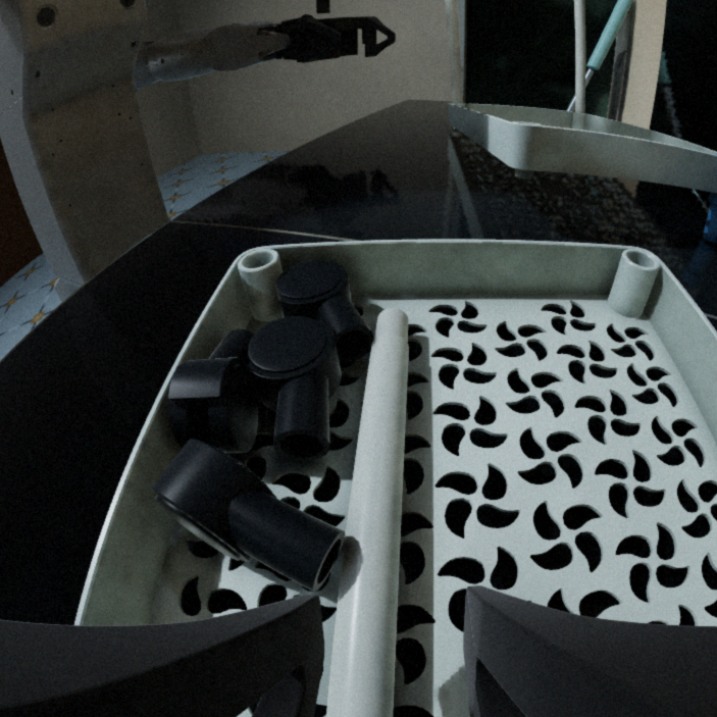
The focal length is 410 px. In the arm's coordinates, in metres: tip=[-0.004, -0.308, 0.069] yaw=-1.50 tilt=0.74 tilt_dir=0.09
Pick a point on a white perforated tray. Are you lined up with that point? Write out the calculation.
White perforated tray: at (645, 160)
Going straight down, the gripper lands at: (401, 643)
Gap right in the picture ≈ 0.160 m
Gap up in the picture ≈ 0.235 m
Picture right, in the arm's axes = (cos(yaw), sin(yaw)) = (cos(-1.50), sin(-1.50)) = (0.071, -0.997)
Picture up, in the arm's axes = (-sin(yaw), cos(yaw)) = (0.997, 0.071)
Move = gap right · picture right + gap up · picture up = 0.160 · (0.071, -0.997) + 0.235 · (0.997, 0.071) = (0.246, -0.143) m
New position = tip + move = (-0.004, -0.308) + (0.246, -0.143) = (0.242, -0.451) m
Length of the move = √(0.246² + (-0.143)²) = 0.285 m
Lined up (within 0.02 m)? 0.285 ≥ 0.02, so no
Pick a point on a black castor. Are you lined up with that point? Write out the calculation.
Black castor: at (278, 358)
Going straight down, the gripper lands at: (401, 643)
Gap right in the picture ≈ -0.041 m
Gap up in the picture ≈ 0.082 m
Picture right, in the arm's axes = (cos(yaw), sin(yaw)) = (cos(-1.50), sin(-1.50)) = (0.071, -0.997)
Picture up, in the arm's axes = (-sin(yaw), cos(yaw)) = (0.997, 0.071)
Move = gap right · picture right + gap up · picture up = -0.041 · (0.071, -0.997) + 0.082 · (0.997, 0.071) = (0.079, 0.047) m
New position = tip + move = (-0.004, -0.308) + (0.079, 0.047) = (0.075, -0.261) m
Length of the move = √(0.079² + 0.047²) = 0.092 m
Lined up (within 0.02 m)? 0.092 ≥ 0.02, so no
